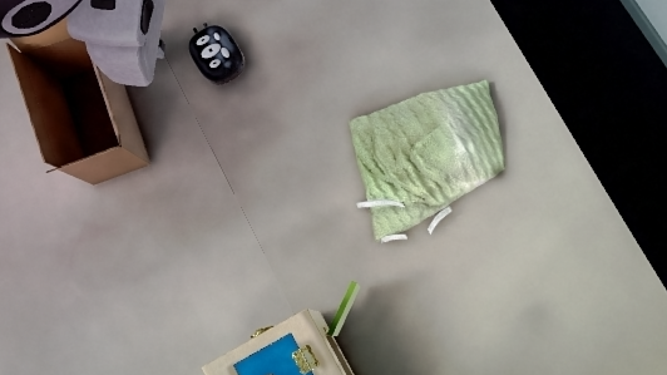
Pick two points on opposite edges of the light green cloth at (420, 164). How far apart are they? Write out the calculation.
True span ~ 16.8 cm
Edges: (362, 176), (502, 148)
Span in pixels = sqrt((502 - 362)**2 + (176 - 148)**2) = 143 px
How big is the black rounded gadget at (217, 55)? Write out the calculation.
True span ~ 6.9 cm
Edges: (200, 30), (233, 79)
Span in pixels = sqrt((233 - 200)**2 + (79 - 30)**2) = 59 px
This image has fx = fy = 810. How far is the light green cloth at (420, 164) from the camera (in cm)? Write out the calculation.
Distance = focal length * true span / span in pixels = 810 * 16.8 / 143 = 95.2 cm
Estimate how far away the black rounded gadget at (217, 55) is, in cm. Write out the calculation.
Distance = focal length * true span / span in pixels = 810 * 6.9 / 59 = 94.7 cm
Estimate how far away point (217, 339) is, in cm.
93.7
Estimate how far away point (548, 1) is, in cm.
143.7
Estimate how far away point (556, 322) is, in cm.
94.0
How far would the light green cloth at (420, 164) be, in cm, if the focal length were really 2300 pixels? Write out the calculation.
Distance = focal length * true span / span in pixels = 2300 * 16.8 / 143 = 270.2 cm
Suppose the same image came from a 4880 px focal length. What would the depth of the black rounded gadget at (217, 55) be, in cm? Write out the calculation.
Distance = focal length * true span / span in pixels = 4880 * 6.9 / 59 = 570.7 cm
